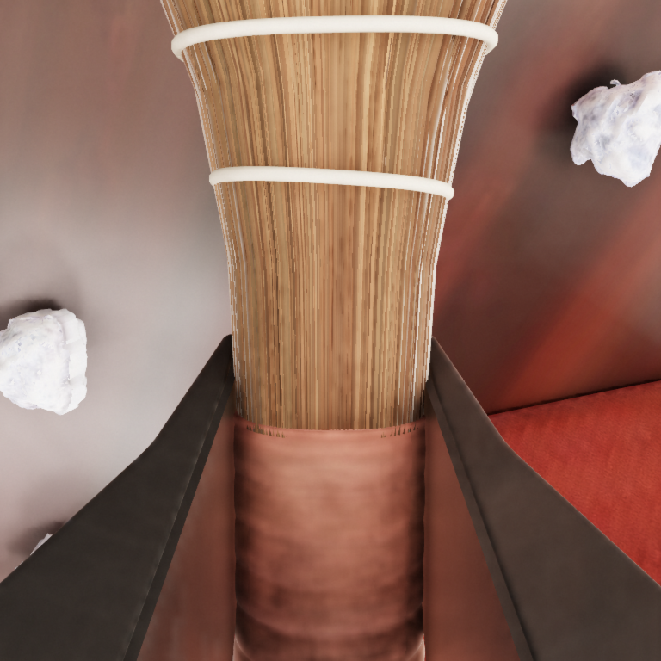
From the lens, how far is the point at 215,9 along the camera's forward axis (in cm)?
8.2

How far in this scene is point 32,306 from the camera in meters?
0.320

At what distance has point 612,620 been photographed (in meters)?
0.059

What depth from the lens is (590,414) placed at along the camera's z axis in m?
0.468

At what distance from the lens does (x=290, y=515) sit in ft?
0.295

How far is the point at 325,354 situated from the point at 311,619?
3.3cm

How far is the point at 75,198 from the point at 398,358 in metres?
0.240

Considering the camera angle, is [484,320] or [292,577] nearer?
[292,577]

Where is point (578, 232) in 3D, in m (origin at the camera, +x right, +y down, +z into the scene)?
(0.130, -0.051, 0.389)

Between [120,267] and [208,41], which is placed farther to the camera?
[120,267]

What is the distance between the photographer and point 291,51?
0.267 ft

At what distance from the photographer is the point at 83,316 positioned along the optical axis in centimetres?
33.1

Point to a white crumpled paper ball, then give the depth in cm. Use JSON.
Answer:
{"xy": [629, 144], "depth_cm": 30.7}

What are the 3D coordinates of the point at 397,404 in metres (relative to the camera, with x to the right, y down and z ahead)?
(0.008, 0.009, 0.089)

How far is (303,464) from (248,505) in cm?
1.1

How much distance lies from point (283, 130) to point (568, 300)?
1.201ft

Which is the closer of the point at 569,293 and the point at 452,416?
the point at 452,416

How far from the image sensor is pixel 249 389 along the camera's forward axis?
91 mm
